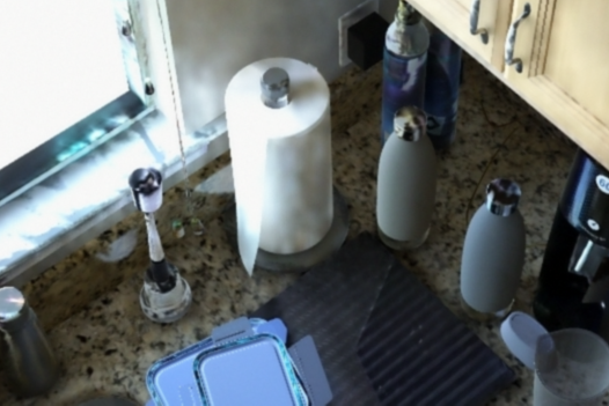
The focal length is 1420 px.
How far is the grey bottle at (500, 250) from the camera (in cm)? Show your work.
Physical size ≈ 8.1 cm
Edge pixels: (464, 246), (524, 254)
Size in the image = sqrt((524 - 464)^2 + (254 - 246)^2) = 61 px
Distance from the camera = focal length * physical size / size in the image = 1420 * 8.1 / 61 = 188.6 cm
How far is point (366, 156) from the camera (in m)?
2.196
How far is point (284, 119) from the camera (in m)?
1.860
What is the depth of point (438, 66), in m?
2.041
